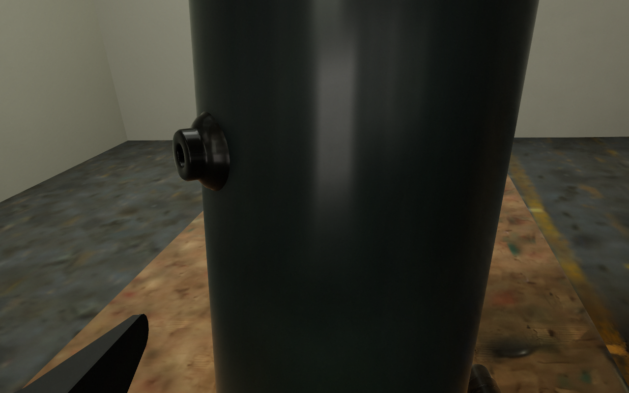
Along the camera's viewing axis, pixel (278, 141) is 8.7 cm out.
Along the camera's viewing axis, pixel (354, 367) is 10.2 cm out.
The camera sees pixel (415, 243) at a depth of 9.3 cm.
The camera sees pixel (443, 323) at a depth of 10.5 cm.
